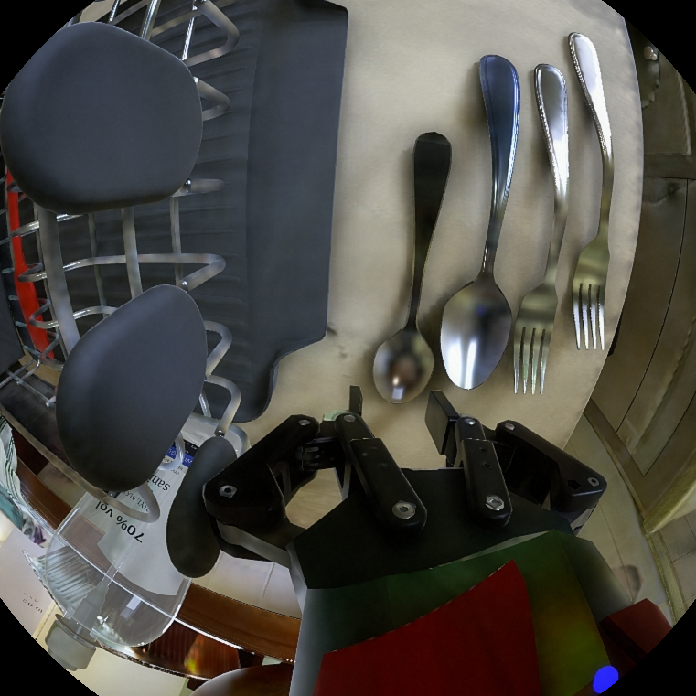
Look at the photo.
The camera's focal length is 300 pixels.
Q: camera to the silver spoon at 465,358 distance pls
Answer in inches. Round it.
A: Roughly 6 inches.
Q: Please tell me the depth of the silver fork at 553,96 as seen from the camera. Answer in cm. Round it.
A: 9 centimetres from the camera.
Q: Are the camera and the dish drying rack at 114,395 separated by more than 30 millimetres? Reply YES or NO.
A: YES
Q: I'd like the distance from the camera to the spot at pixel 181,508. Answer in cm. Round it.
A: I'd say 7 centimetres.
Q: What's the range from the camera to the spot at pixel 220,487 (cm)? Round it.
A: Around 7 centimetres.
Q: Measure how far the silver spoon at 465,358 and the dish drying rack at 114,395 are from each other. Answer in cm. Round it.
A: roughly 16 centimetres
